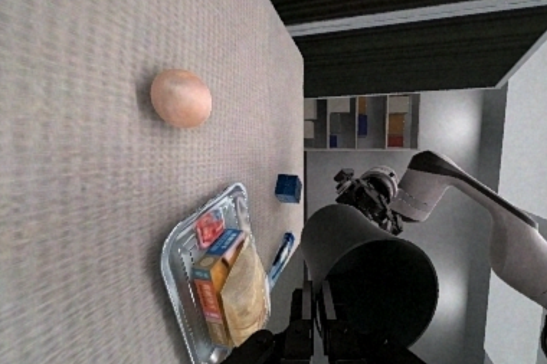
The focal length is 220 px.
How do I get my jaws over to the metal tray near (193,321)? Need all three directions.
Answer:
15.5 cm left, 13.0 cm down, 12.8 cm forward
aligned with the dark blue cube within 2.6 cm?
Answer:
no
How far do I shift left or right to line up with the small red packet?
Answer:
13.7 cm left
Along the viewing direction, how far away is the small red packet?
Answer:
30.6 cm
